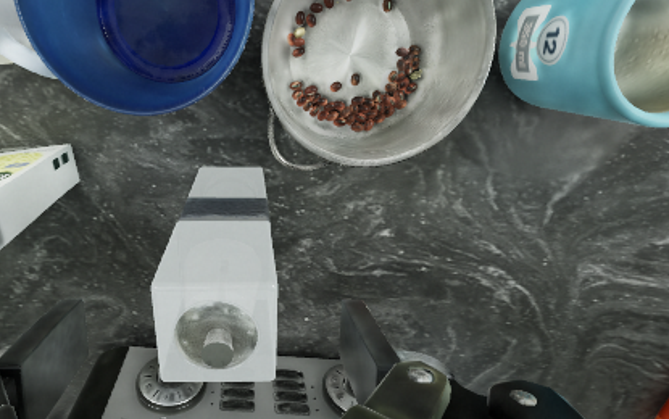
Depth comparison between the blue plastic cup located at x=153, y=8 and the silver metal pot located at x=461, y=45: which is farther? The silver metal pot.
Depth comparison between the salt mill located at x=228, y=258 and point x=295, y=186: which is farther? Point x=295, y=186.
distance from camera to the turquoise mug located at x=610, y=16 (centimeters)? Around 19.8 centimeters.
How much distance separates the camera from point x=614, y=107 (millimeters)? Around 215 millimeters.
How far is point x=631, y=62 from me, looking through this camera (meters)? Around 0.275 meters.
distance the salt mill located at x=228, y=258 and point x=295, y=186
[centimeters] Around 14.1 centimeters.
